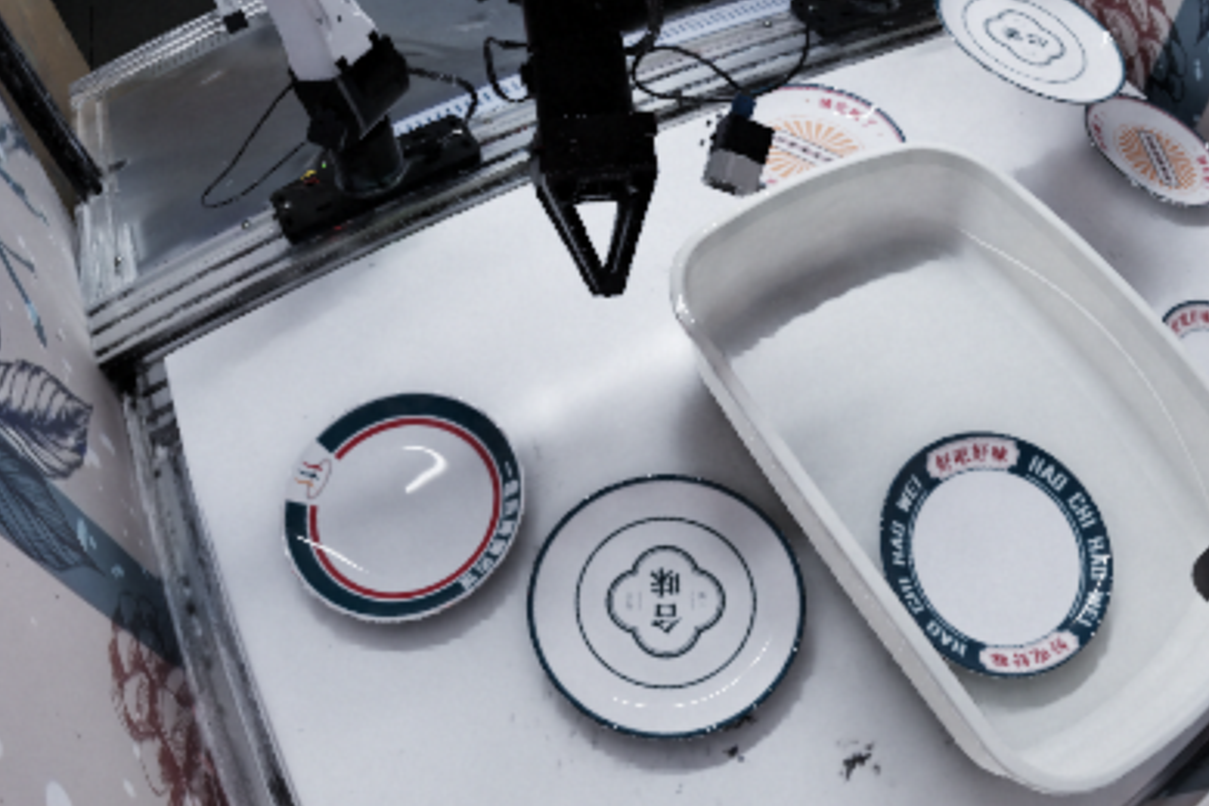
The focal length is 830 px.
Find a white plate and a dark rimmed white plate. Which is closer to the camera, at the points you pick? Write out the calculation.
White plate: at (630, 633), depth ≈ 52.1 cm
Dark rimmed white plate: at (358, 494), depth ≈ 59.5 cm
Comparison: 52.1 < 59.5
Answer: white plate
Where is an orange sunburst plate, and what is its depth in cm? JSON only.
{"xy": [1179, 178], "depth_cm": 65.4}
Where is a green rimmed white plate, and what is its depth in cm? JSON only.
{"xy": [974, 568], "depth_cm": 50.3}
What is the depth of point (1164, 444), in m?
0.51
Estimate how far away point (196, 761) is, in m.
0.53
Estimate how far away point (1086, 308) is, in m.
0.54
